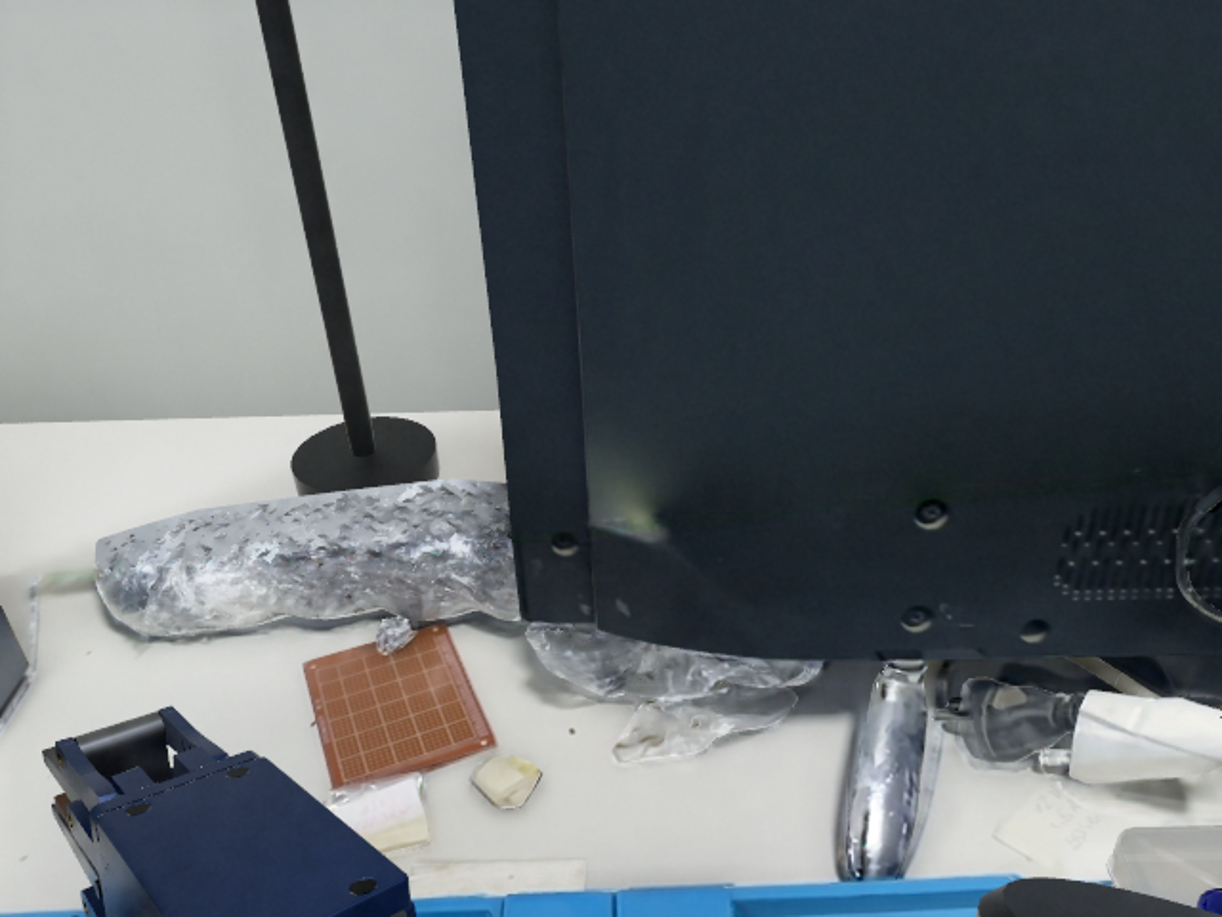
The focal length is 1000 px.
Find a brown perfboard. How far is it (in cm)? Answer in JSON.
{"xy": [375, 698], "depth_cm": 46.9}
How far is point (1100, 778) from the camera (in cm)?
39.1
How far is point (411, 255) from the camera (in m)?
0.67
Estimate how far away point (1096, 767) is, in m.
0.39
